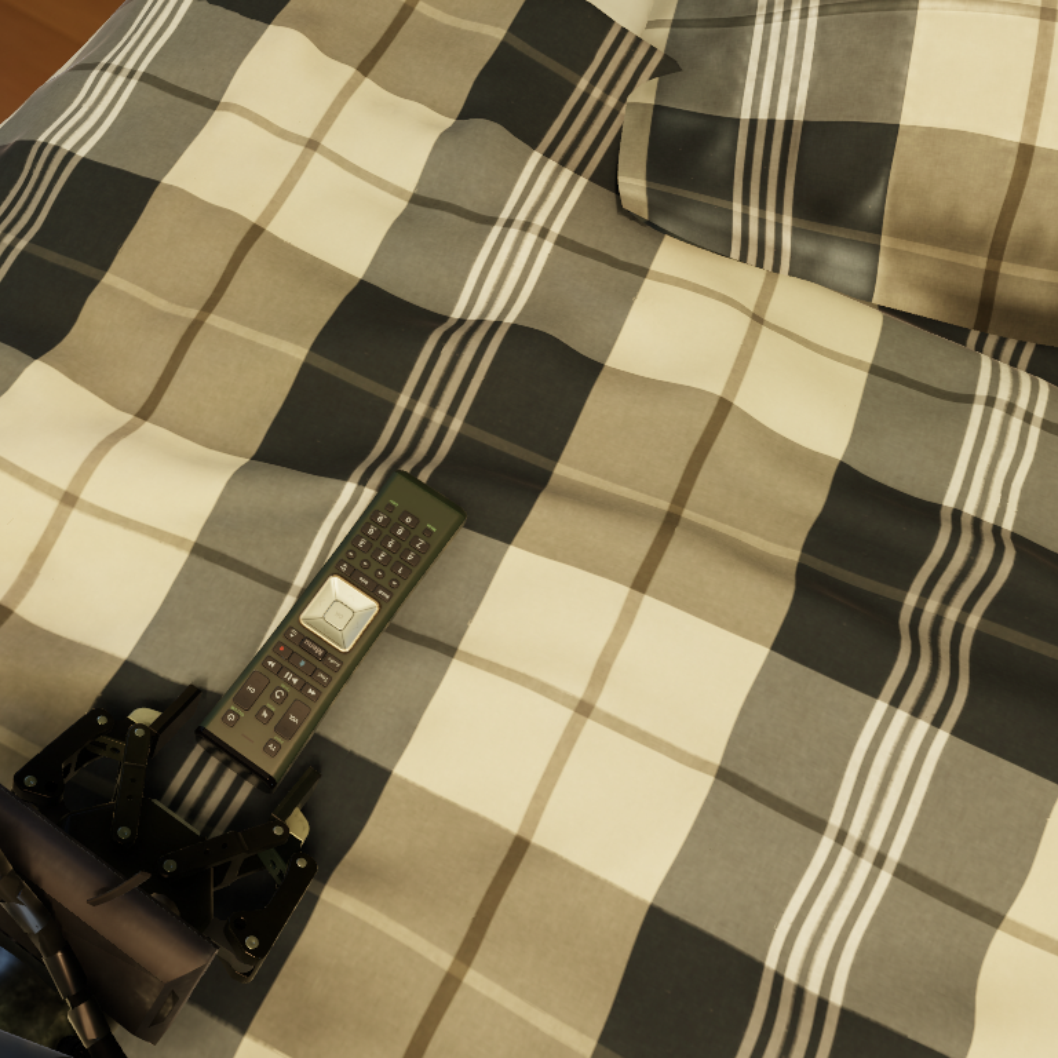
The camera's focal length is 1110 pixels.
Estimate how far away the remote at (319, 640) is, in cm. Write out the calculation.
Real size ≈ 18.8 cm
Edge pixels: (229, 768), (430, 486)
Apparent size = √((430 - 229)² + (768 - 486)²) = 346 px
Distance = focal length × real size / apparent size = 1110 × 18.8 / 346 = 60.3 cm
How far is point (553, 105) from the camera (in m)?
0.758
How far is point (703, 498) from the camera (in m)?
0.652
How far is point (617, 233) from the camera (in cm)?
70.4
